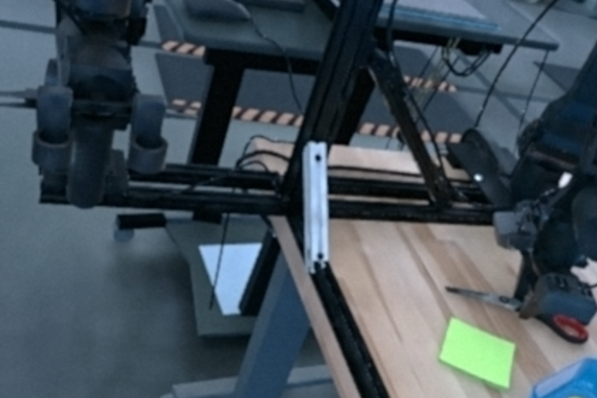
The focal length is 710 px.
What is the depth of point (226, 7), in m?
1.135
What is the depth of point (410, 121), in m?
0.837
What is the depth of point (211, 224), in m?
2.079
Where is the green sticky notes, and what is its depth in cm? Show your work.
Position in the image: (478, 357)
Opposite edges: (443, 339), (510, 368)
Size in the image = sqrt((510 - 443)^2 + (368 - 339)^2) = 73 px
Physical size ≈ 7.6 cm
Distance = focal length * physical size / size in the image = 710 * 7.6 / 73 = 73.9 cm
